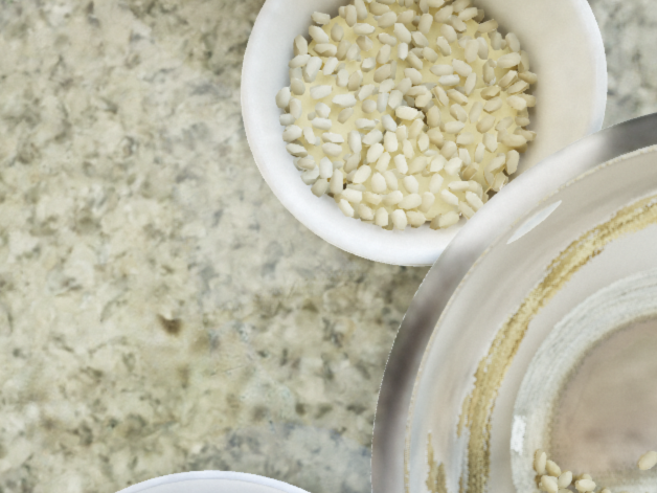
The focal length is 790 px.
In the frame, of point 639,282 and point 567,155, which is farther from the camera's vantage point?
point 639,282

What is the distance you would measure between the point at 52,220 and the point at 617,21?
0.27m

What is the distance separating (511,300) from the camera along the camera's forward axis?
1.002ft

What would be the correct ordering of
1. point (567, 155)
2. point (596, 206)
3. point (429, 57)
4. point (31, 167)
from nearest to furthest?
point (567, 155) < point (596, 206) < point (429, 57) < point (31, 167)

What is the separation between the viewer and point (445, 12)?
12.32 inches

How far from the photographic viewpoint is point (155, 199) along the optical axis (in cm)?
35.8

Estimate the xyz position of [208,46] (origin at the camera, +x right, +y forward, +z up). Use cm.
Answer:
(-5.4, 36.1, 9.0)

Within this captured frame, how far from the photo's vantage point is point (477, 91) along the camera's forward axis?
1.032 feet

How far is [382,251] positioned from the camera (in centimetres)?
27.9

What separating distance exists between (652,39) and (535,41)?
0.210ft

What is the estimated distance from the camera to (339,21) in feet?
1.03

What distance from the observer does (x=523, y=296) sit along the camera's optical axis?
1.012 ft

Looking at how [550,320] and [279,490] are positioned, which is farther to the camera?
[550,320]

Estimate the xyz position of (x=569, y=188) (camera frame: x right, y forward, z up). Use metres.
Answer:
(0.082, 0.268, 0.020)

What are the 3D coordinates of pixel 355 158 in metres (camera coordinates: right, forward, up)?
(0.010, 0.306, 0.034)

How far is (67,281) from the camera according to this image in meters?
0.36

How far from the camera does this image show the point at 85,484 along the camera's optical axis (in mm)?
350

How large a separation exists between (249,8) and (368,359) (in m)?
0.17

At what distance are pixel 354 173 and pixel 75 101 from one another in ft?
0.47

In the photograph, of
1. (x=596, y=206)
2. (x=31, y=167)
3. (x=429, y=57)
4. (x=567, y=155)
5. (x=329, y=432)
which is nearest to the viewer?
(x=567, y=155)

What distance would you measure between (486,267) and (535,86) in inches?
3.41

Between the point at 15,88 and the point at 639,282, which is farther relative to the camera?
the point at 15,88

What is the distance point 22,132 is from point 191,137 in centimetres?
8.0
